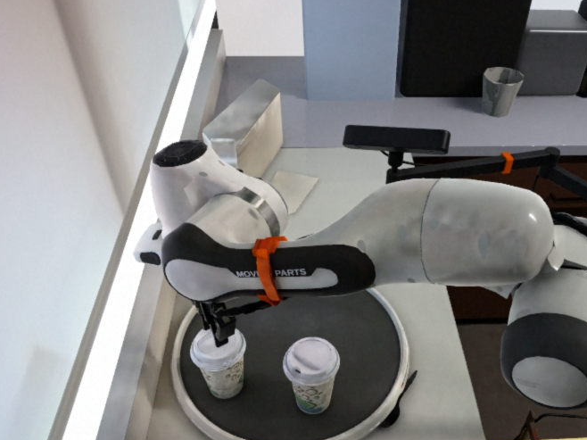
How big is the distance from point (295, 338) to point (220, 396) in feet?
0.61

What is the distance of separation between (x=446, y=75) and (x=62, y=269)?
1.36m

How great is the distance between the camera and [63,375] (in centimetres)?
88.6

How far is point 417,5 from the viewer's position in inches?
66.29

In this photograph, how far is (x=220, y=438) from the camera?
942 mm

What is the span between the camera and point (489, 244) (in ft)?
1.65

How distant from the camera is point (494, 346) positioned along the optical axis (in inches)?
84.12

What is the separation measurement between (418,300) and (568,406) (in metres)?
0.71

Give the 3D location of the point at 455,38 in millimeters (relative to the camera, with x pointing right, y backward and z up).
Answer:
(499, -1741, 553)

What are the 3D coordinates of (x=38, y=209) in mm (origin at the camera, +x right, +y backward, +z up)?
(-362, -839, 13)

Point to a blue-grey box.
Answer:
(363, 53)

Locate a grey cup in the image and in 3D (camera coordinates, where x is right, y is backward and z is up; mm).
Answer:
(499, 103), at (641, -1742, 359)

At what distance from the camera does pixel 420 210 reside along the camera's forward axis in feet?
1.78

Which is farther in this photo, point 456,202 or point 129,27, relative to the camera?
point 129,27

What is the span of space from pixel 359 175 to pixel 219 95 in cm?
62.5

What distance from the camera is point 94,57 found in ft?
3.56

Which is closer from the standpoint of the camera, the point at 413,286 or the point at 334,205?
the point at 413,286

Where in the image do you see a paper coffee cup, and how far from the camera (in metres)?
(313, 402), 0.935 metres

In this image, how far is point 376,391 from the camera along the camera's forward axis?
1.00 m

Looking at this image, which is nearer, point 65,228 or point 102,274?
point 65,228
